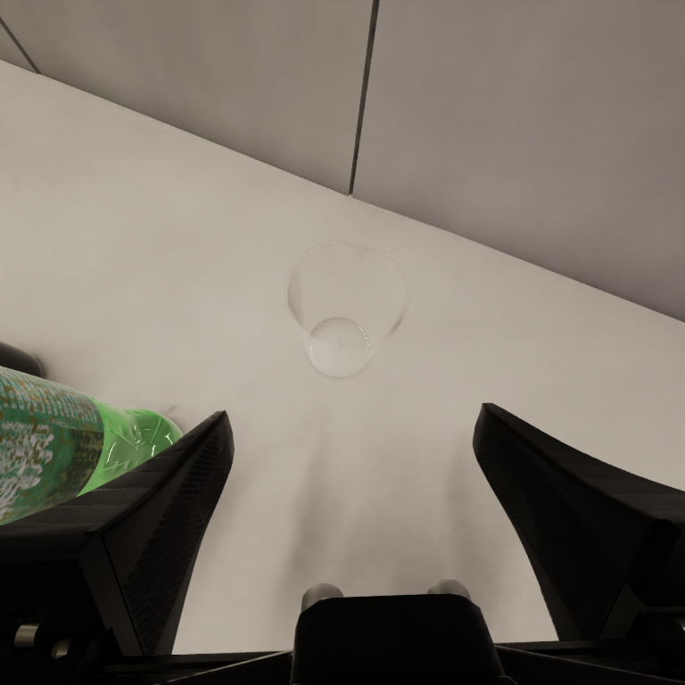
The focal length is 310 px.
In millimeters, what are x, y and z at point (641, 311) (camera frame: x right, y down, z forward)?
(298, -31, 304)

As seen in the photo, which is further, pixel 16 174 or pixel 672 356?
pixel 16 174

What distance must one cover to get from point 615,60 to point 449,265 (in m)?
0.17

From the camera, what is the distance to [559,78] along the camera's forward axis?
188 millimetres

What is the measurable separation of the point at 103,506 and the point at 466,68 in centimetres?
28.4

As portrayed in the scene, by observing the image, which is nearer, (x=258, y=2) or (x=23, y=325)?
(x=258, y=2)

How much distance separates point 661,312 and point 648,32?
10.36 inches

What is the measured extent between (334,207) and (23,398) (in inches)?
11.42

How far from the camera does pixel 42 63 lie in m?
0.35

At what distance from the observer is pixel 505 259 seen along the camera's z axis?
0.32 m

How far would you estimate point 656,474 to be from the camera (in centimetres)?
24.8

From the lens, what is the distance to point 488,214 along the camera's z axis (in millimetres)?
288

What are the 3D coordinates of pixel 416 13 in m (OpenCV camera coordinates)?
(0.045, -0.199, 0.186)

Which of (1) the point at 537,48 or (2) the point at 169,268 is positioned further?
(2) the point at 169,268

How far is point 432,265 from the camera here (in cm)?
30.6

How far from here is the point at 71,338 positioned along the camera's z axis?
253mm

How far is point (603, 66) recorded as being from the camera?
17.7 cm

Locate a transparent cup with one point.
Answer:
(340, 325)
